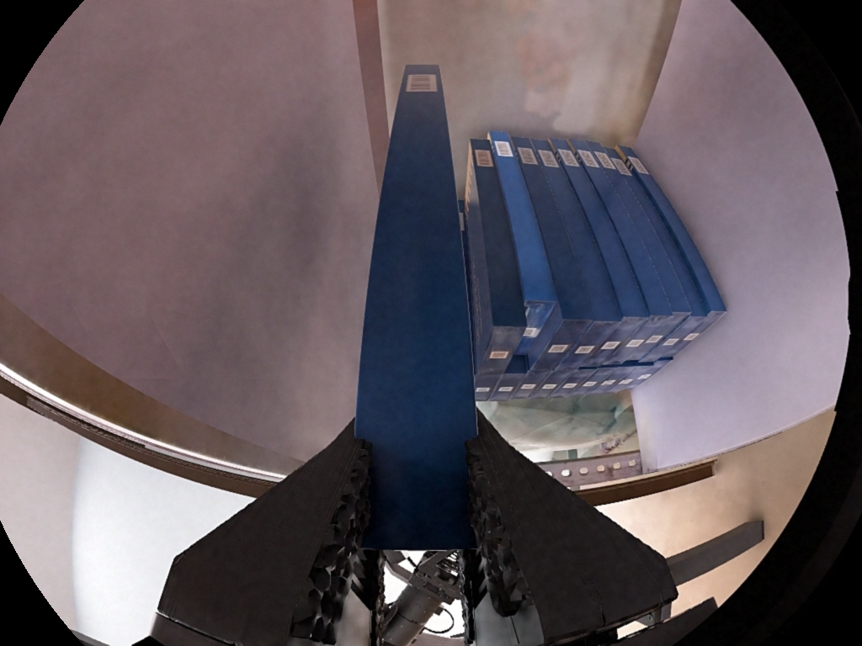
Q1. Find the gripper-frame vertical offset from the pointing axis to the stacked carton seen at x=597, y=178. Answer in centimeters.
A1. It's 5.9 centimeters up.

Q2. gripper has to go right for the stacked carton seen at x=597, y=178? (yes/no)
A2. yes

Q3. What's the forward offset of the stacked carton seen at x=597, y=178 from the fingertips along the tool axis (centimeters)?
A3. Something like 27.6 centimeters.

